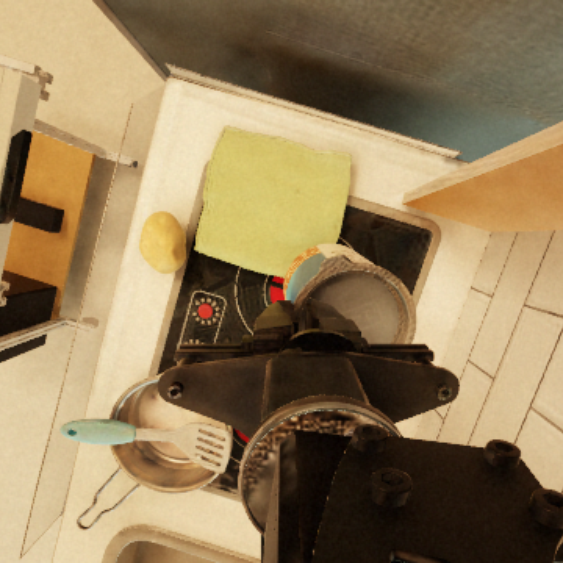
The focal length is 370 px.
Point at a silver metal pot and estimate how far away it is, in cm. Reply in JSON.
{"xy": [164, 457], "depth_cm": 32.4}
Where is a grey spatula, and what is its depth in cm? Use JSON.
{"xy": [83, 429], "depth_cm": 27.8}
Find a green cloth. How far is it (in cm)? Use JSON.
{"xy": [288, 202], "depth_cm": 28.7}
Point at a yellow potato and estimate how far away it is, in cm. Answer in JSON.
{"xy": [166, 255], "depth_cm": 27.8}
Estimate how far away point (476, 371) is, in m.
0.255
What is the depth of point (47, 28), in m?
0.950
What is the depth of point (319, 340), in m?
0.133
